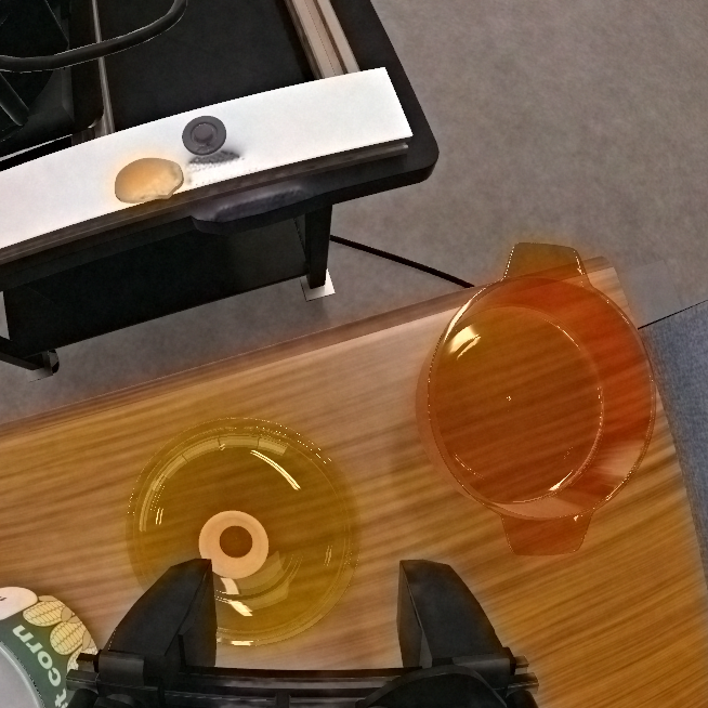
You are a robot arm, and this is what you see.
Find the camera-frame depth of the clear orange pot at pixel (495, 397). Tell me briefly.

Somewhere near 220 mm.

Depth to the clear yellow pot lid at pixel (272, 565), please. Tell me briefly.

About 191 mm.

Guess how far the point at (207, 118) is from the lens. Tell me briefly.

Approximately 252 mm.

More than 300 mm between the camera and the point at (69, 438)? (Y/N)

N

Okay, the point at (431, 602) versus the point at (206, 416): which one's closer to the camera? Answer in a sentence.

It's the point at (431, 602).

